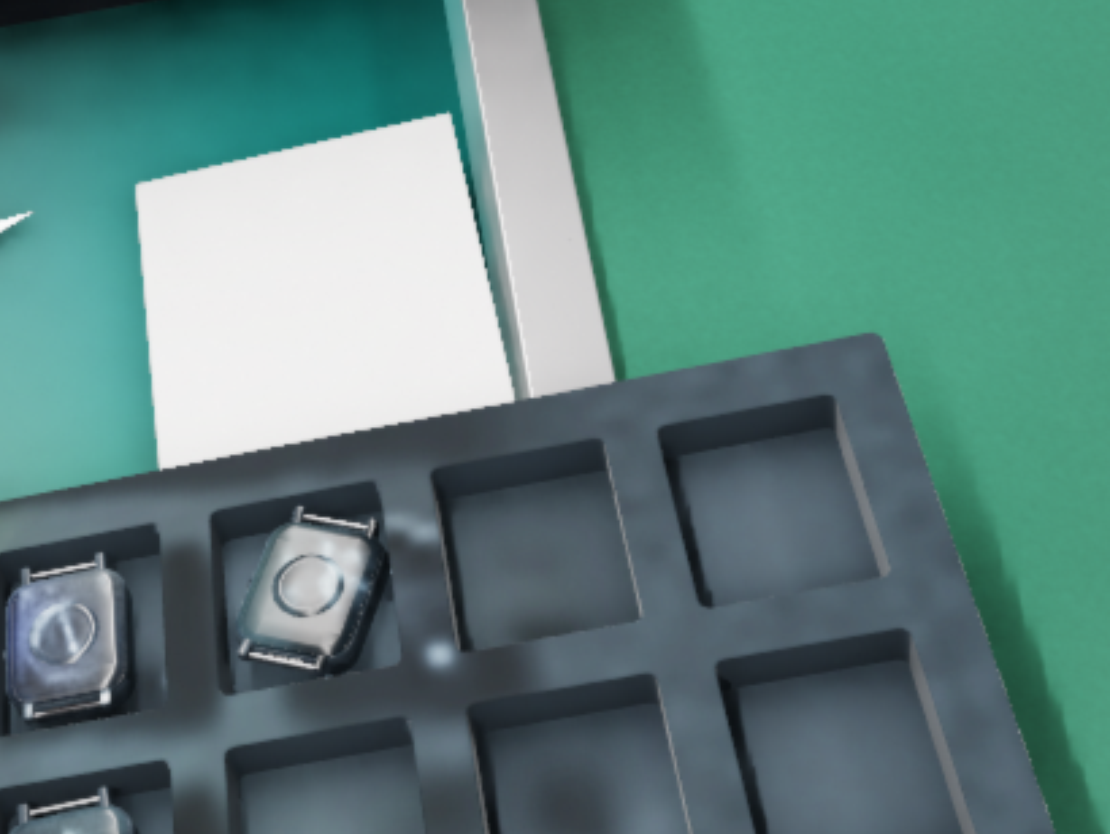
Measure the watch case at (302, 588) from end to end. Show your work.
Actual span ≈ 4.0 cm
Edge pixels: (254, 572), (375, 612)
Span in pixels = √((375 − 254)² + (612 − 572)²) = 127 px
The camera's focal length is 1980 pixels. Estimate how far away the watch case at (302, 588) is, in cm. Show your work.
Distance from the camera = focal length × actual span ÷ span in pixels = 1980 × 4.0 ÷ 127 = 62.4 cm
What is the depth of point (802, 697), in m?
0.557
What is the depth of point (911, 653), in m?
0.550
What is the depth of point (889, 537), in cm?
56.1
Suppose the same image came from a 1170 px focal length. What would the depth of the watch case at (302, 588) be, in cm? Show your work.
Distance from the camera = focal length × actual span ÷ span in pixels = 1170 × 4.0 ÷ 127 = 36.9 cm
